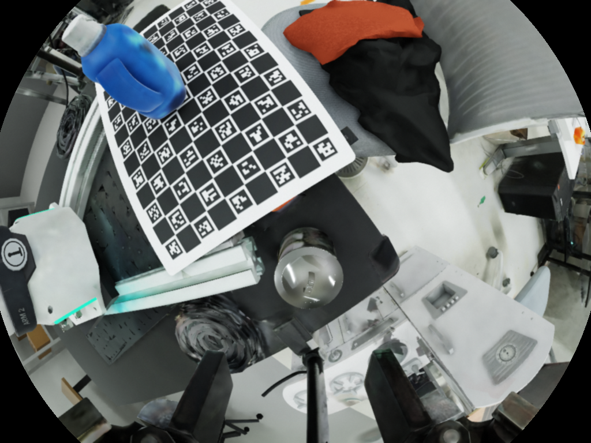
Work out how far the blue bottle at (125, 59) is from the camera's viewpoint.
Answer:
about 77 millimetres
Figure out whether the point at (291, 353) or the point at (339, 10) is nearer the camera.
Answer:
the point at (339, 10)
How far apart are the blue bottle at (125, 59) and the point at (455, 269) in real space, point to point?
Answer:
about 891 millimetres
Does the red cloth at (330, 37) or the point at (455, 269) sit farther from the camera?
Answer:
the point at (455, 269)
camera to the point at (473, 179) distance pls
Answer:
about 935 millimetres
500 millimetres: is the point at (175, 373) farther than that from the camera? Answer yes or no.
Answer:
no
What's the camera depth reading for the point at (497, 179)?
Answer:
about 922 millimetres
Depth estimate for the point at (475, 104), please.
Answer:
about 261 millimetres
